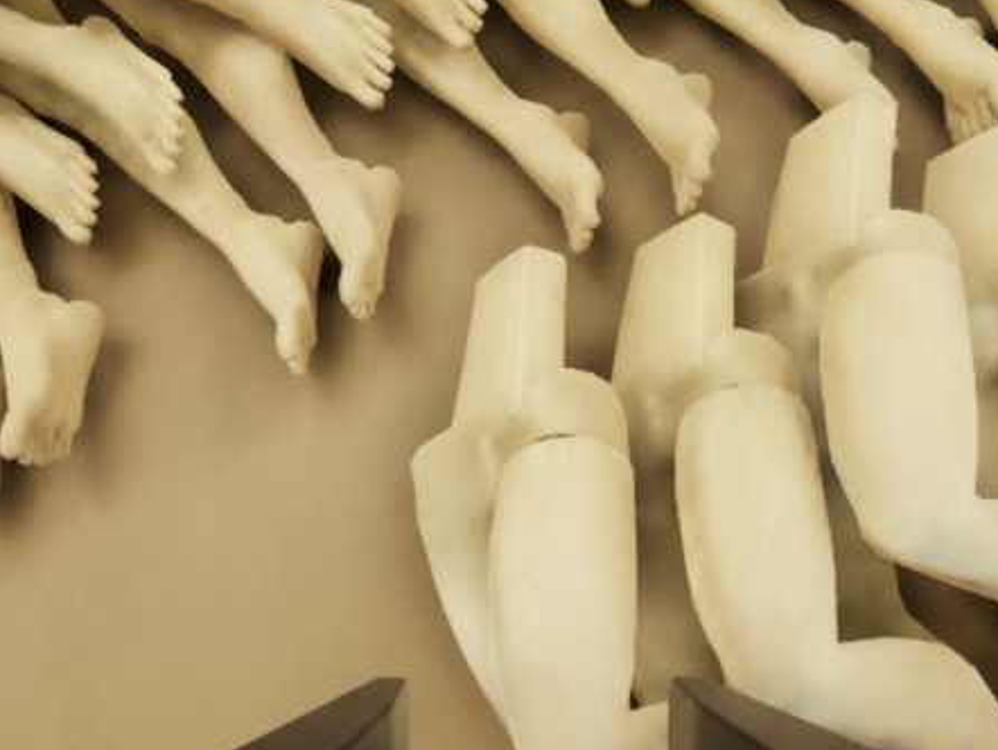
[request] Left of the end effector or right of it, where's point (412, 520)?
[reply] Left.
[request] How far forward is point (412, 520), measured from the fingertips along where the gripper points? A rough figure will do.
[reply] 8 cm.
